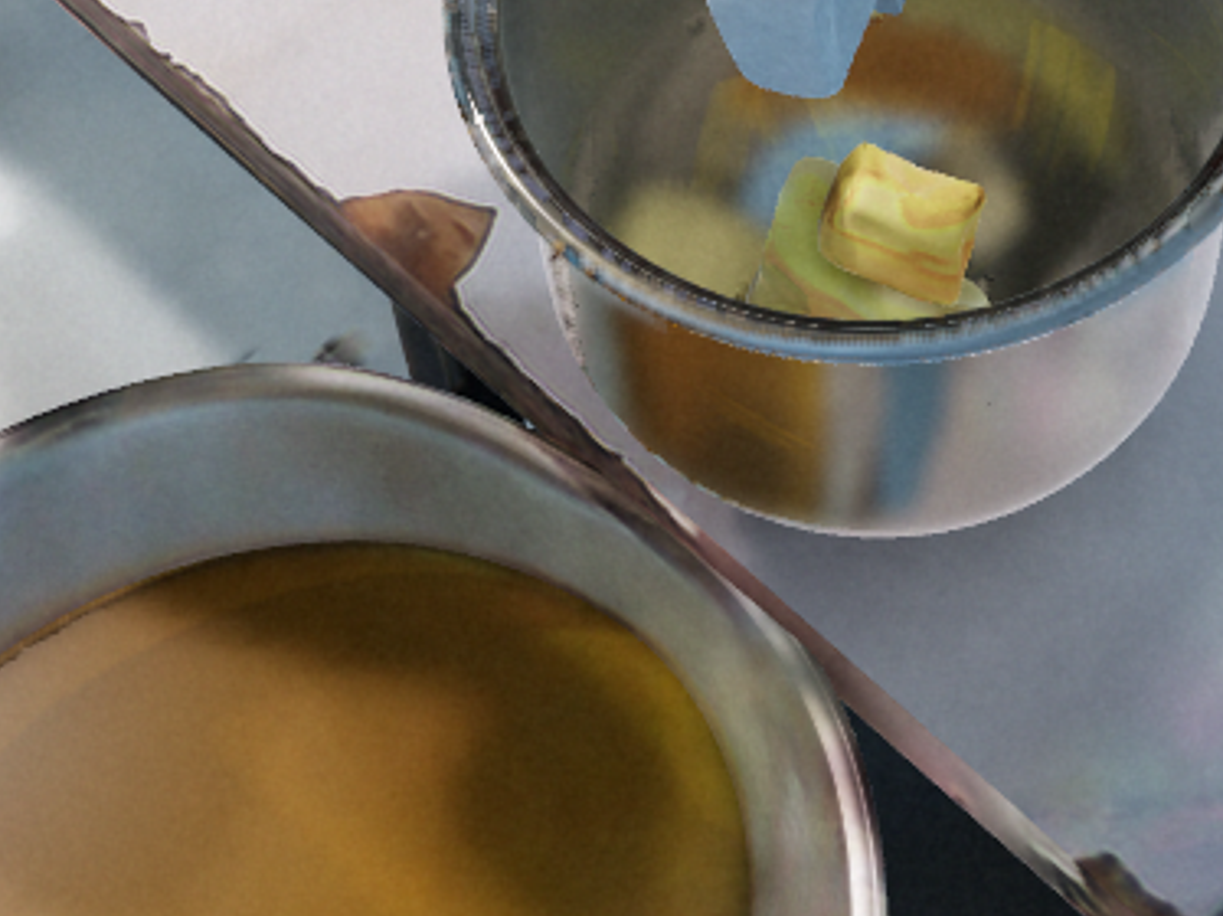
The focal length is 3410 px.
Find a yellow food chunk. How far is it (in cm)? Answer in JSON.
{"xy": [881, 227], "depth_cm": 154.2}
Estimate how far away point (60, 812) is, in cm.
167.9
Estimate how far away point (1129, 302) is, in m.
1.375
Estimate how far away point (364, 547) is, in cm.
174.1
